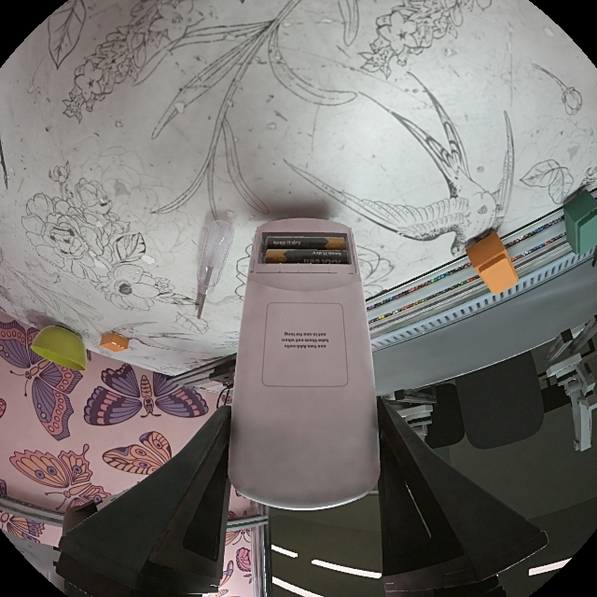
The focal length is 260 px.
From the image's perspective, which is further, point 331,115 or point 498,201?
point 498,201

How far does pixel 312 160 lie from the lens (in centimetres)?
12.4

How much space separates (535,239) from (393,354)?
0.891 feet

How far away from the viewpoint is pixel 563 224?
5.55 inches

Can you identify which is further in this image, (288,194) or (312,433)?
(288,194)

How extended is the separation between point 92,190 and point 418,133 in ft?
0.648

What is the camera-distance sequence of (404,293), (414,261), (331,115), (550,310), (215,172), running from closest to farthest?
(331,115)
(215,172)
(414,261)
(404,293)
(550,310)

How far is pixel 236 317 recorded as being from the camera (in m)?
0.275

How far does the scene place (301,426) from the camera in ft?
0.279

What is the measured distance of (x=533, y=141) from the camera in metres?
0.091

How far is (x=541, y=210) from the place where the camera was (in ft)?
0.445

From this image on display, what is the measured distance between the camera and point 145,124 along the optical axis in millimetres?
95

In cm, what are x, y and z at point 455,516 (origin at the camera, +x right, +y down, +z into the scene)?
(3.4, 4.7, 3.5)

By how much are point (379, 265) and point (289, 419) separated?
5.98 inches

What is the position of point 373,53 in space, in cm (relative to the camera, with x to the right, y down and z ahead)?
(3.2, -10.5, 7.3)

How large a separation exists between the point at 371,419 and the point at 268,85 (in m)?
0.145

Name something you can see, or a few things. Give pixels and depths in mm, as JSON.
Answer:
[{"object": "screwdriver", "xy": [208, 273], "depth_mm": 177}, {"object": "orange block", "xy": [501, 275], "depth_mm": 171}, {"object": "lime green bowl", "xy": [68, 355], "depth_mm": 279}, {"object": "green block", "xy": [583, 235], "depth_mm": 118}, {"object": "battery", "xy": [293, 242], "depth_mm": 137}, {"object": "white remote control", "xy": [323, 344], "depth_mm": 102}]

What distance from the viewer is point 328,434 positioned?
0.084 m
